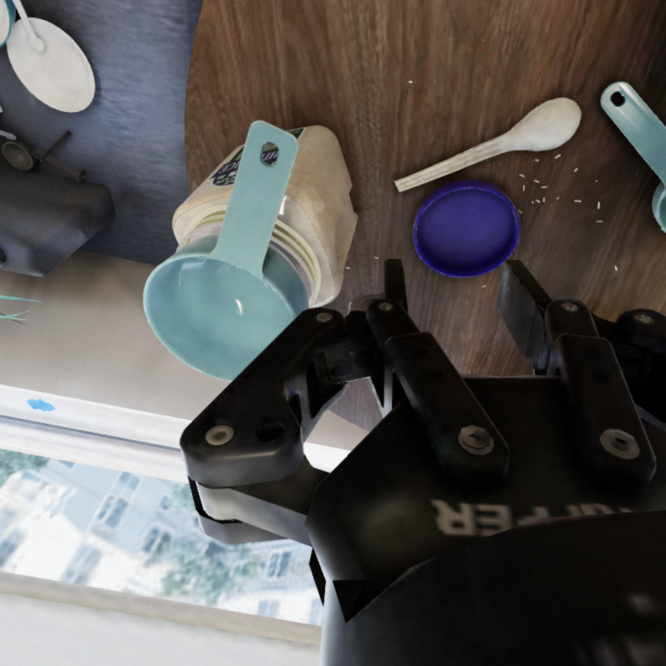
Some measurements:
<question>The teal container seen at column 200, row 322 is how far from the blue purple jar lid seen at column 450, row 222, in inches? Number only.</question>
<answer>9.1</answer>
<question>The spoon seen at column 534, row 133 is how far from the spot at column 231, row 91, in inches? Number only.</question>
<answer>9.4</answer>
<question>The spot at column 626, row 509 is how far from the spot at column 494, row 372, in inches? Number only.</question>
<answer>18.0</answer>
<question>The spot at column 427, row 92 is how far from the spot at column 219, row 327, in inches? Number only.</question>
<answer>9.1</answer>
<question>The spot at column 434, row 188 is how far from the spot at column 302, row 336, in inches? Number only.</question>
<answer>11.2</answer>
<question>checking depth order, the spot at column 302, row 336 or the spot at column 626, row 509 nearer the camera?</question>
<answer>spot at column 626, row 509</answer>
